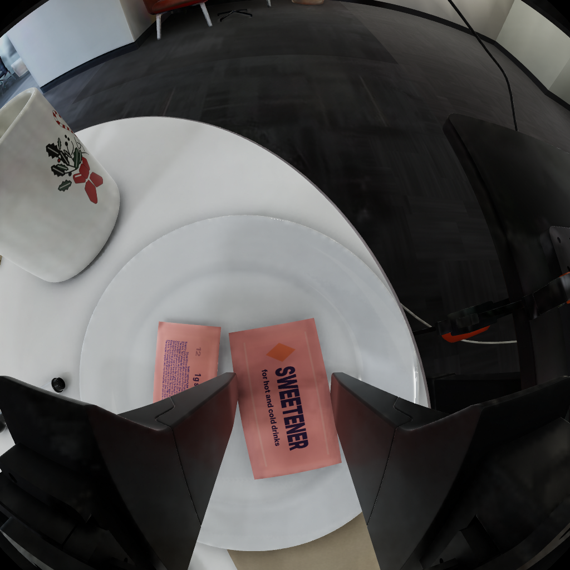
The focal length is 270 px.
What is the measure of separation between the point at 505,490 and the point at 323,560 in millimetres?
153

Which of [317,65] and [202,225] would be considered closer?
[202,225]

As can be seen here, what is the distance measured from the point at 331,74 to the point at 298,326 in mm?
1825

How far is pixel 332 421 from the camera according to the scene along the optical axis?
9.3 cm

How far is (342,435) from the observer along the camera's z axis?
7.5 centimetres

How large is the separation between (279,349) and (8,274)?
0.845ft

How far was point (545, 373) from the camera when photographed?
0.116 m

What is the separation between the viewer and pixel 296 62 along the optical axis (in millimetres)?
1363

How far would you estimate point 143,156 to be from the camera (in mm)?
180

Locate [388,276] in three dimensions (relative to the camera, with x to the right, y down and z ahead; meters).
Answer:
(0.368, -0.031, 0.898)

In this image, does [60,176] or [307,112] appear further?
[307,112]

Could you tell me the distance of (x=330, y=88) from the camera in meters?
1.250

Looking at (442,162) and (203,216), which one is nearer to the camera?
(203,216)

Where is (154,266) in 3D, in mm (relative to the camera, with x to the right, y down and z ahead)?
(-75, -10, 140)

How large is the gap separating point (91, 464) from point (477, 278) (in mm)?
1193

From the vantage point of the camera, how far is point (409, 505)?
3.5 centimetres

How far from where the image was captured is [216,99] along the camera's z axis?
48.04 inches

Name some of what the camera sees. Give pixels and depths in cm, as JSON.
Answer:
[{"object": "pink packet", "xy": [277, 374], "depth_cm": 9.9}]
